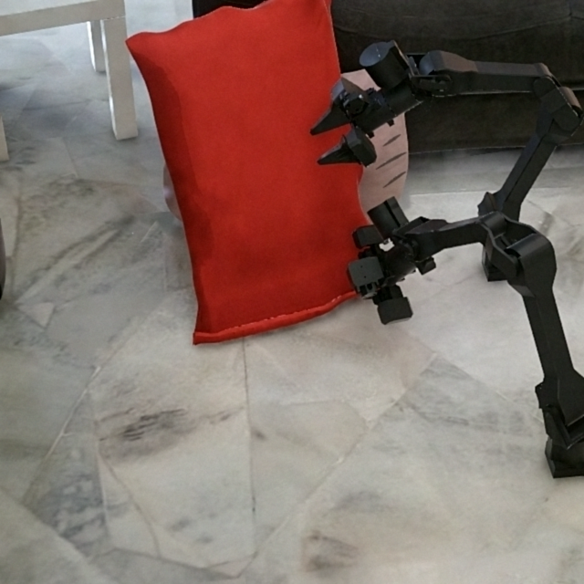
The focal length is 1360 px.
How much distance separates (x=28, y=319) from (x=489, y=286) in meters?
0.883

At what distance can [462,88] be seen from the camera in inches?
91.67

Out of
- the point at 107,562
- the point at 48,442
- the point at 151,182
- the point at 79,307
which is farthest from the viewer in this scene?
the point at 151,182

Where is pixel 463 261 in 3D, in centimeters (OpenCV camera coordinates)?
(33.8, -6.0, 268.3)

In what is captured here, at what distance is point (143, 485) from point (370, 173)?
776mm

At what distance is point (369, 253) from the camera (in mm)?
2487

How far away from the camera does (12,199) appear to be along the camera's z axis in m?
2.847

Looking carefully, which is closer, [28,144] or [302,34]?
[302,34]

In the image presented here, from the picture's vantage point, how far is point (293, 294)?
8.332 ft

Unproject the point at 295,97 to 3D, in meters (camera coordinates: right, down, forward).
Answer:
(0.006, -0.354, 2.468)

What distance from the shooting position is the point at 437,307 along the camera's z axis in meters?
2.582

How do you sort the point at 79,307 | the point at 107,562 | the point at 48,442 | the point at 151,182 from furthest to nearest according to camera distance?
the point at 151,182 > the point at 79,307 > the point at 48,442 > the point at 107,562

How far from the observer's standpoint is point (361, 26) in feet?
8.518

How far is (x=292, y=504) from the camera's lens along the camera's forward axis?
7.314 feet

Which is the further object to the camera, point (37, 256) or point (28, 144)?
point (28, 144)

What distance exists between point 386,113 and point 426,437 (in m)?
0.562

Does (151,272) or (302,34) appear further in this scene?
(151,272)

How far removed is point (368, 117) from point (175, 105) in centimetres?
34.4

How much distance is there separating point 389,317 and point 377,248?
13.3cm

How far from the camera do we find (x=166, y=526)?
2.197m

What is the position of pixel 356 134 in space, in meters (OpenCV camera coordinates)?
(0.109, -0.267, 2.305)

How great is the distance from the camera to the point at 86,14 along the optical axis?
2.778 m

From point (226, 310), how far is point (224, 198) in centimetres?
21.7
